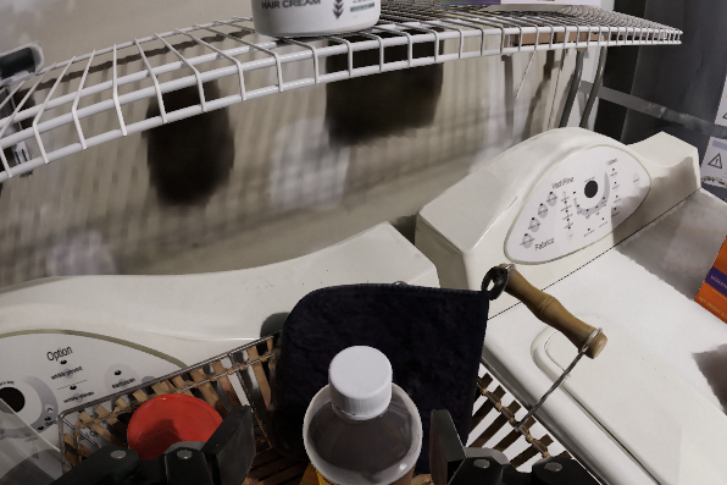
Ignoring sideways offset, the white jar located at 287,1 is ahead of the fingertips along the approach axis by 4.6 inches.
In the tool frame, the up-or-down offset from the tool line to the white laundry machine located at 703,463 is 6.1 inches down.
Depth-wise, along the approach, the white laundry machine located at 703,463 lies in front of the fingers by 4.9 inches.
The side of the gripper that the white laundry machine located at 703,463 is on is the right.
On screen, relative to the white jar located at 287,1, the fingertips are lower.
